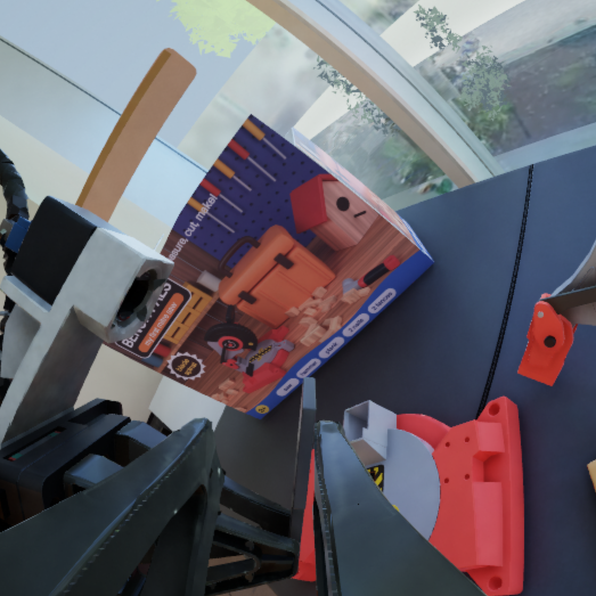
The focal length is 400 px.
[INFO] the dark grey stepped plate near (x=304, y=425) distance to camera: 0.109 metres
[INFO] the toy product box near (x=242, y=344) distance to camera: 0.567 metres
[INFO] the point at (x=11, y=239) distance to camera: 0.118 metres
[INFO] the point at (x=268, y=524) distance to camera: 0.130 metres
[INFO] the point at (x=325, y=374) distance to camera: 0.579 metres
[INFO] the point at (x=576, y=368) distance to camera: 0.268 metres
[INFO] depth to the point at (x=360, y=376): 0.507 metres
